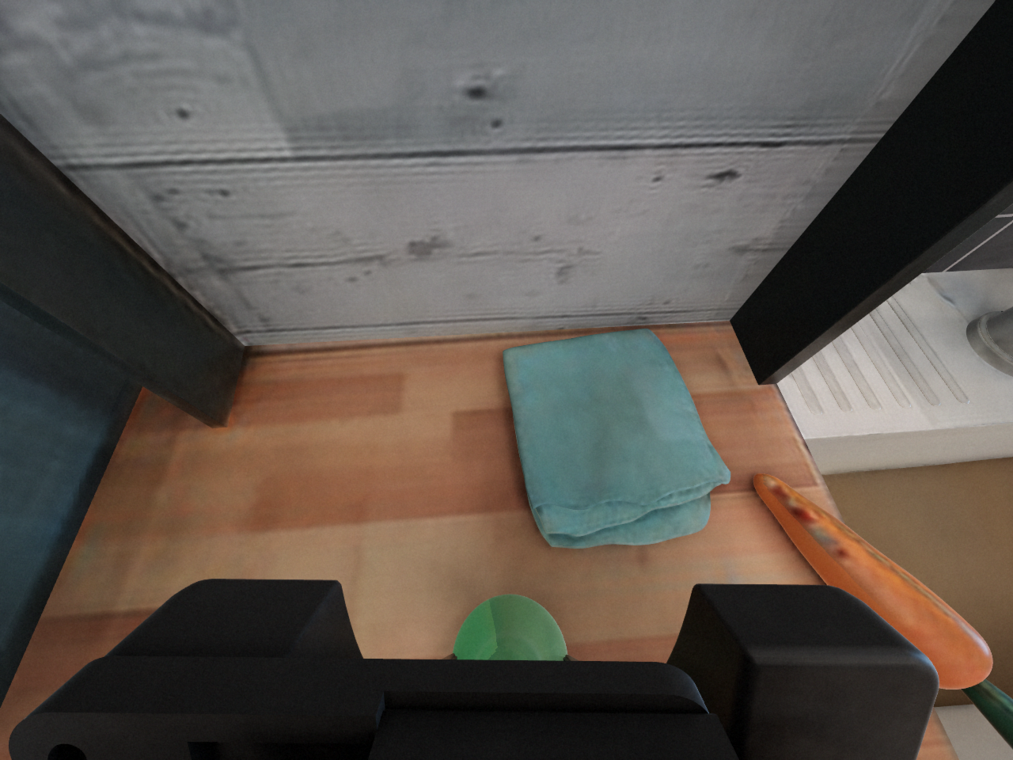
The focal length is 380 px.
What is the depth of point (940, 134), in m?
0.133
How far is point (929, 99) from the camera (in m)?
0.136
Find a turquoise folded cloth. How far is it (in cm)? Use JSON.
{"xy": [620, 412], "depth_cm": 21.4}
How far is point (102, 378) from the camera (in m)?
0.222
